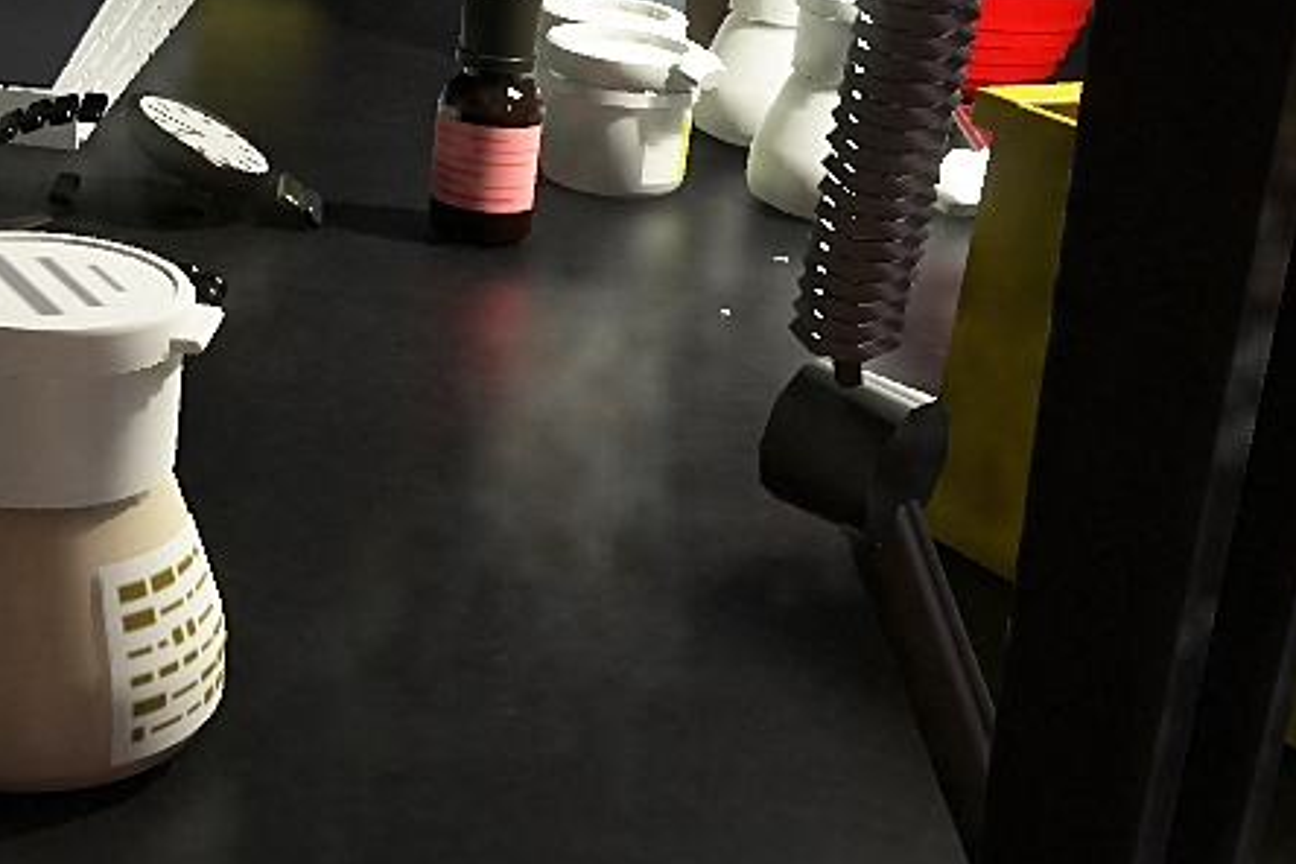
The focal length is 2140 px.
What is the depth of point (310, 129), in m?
0.589
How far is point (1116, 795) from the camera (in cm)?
12.1
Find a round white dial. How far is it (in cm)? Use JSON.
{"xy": [229, 159], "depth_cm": 49.5}
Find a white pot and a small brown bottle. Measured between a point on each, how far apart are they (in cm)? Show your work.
White pot: at (652, 153), depth ≈ 55.9 cm
Small brown bottle: at (483, 147), depth ≈ 49.6 cm
Gap in the image plane ≈ 4.3 cm
Depth gap = 55.9 − 49.6 = 6.3 cm
Total distance = √(gap in the image plane² + depth gap²) = √(4.3² + 6.3²) = 7.6 cm
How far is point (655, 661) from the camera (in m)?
0.327
